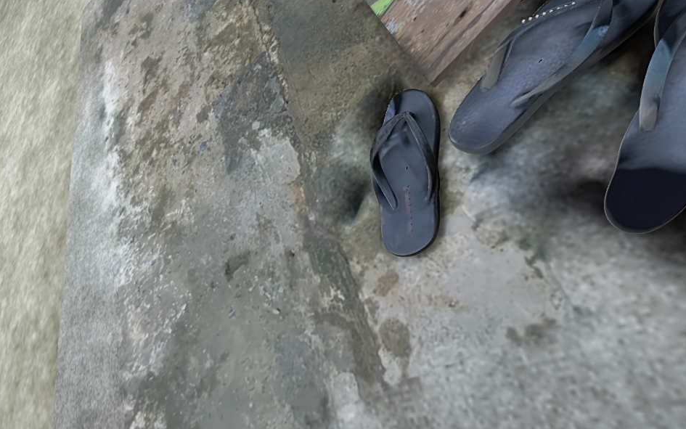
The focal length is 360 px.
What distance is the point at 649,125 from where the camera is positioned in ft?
1.331

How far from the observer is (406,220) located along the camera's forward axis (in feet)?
1.792

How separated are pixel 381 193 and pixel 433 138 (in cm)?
11.4

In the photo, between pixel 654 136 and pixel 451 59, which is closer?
pixel 654 136

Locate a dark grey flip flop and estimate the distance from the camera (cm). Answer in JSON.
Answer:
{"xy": [403, 177], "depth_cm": 56.8}

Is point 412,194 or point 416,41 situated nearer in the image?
point 412,194

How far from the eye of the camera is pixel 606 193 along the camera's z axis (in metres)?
0.416

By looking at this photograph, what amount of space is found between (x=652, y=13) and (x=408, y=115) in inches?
12.31

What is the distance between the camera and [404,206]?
0.554m

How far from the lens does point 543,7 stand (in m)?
0.508

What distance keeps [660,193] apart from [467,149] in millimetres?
219

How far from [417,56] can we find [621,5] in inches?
10.29

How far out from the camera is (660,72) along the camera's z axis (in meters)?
0.402

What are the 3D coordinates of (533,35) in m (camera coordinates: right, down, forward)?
(0.266, -0.246, 0.506)

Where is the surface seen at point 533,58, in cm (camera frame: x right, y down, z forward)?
(26.1, -21.3, 49.8)

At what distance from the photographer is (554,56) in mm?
484

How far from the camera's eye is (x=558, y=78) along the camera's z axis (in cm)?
45.4

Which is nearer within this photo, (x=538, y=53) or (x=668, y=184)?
(x=668, y=184)
